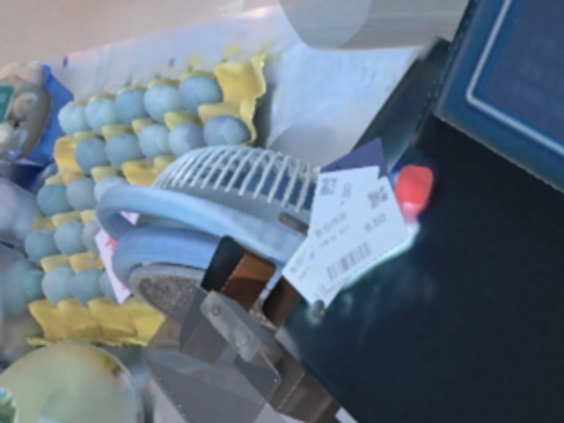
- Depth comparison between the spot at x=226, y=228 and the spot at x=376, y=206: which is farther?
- The spot at x=226, y=228, it's more distant.
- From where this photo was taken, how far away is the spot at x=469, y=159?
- Around 38.2 cm.
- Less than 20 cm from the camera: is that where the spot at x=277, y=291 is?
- no
